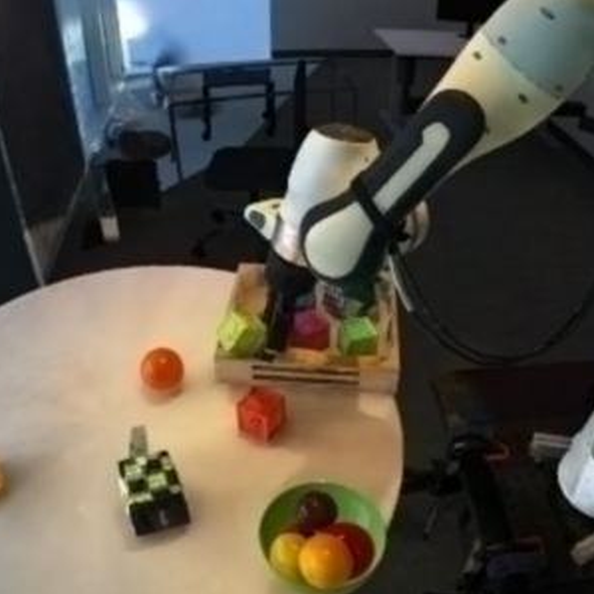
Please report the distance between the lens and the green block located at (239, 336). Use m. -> 0.992 meters.
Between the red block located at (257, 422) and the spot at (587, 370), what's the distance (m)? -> 0.652 meters.
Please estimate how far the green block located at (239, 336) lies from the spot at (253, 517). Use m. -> 0.293 meters.
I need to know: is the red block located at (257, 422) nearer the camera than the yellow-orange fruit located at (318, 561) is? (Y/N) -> N.
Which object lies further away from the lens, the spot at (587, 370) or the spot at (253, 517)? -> The spot at (587, 370).
